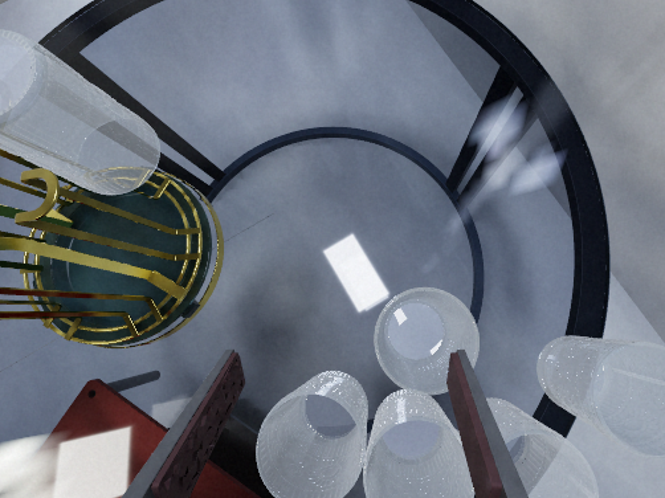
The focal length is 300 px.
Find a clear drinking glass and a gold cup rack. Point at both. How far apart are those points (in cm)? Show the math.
Clear drinking glass: pixel (417, 338), depth ~ 31.1 cm
Gold cup rack: pixel (102, 276), depth ~ 32.8 cm
Difference in the image plane ~ 34.7 cm
Depth difference = 32.8 - 31.1 = 1.7 cm
Distance = sqrt(difference in the image plane**2 + depth difference**2) = sqrt(34.7**2 + 1.7**2) = 34.7 cm
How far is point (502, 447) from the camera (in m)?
0.095
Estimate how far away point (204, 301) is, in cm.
32.5
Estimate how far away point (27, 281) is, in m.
0.308
